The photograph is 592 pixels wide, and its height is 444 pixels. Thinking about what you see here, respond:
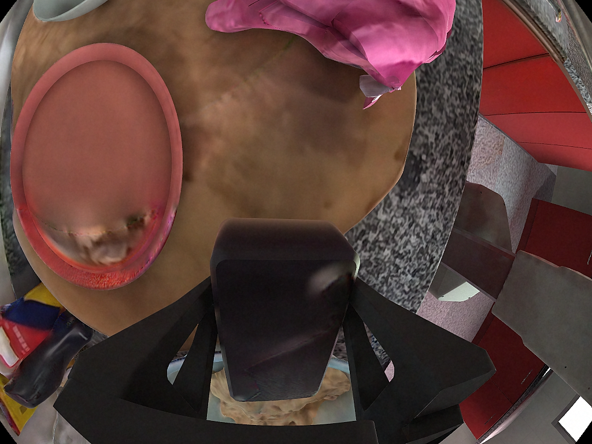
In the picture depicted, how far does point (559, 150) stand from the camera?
0.723 metres

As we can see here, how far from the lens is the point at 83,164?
12.0 centimetres

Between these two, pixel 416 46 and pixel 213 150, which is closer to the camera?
pixel 416 46

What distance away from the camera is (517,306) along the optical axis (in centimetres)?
36.1

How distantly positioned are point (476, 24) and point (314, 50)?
315 mm

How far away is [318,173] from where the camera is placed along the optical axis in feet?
0.550

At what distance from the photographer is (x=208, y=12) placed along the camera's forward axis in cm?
11.0

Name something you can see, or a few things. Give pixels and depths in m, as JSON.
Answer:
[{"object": "black bottle", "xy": [72, 339], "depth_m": 0.211}, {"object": "black rectangular block", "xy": [260, 281], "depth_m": 0.081}]

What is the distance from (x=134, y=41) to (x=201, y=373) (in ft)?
0.712

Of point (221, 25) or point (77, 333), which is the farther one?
point (77, 333)

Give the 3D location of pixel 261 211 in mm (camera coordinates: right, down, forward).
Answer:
(-24, -7, 170)

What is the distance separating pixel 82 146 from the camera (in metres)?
0.116

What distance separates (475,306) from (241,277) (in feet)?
6.362

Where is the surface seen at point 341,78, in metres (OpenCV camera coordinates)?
(0.032, -0.102, 0.151)

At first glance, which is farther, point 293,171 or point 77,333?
point 77,333

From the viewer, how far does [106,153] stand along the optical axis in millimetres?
121

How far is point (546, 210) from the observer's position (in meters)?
1.067

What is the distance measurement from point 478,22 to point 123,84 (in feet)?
1.473
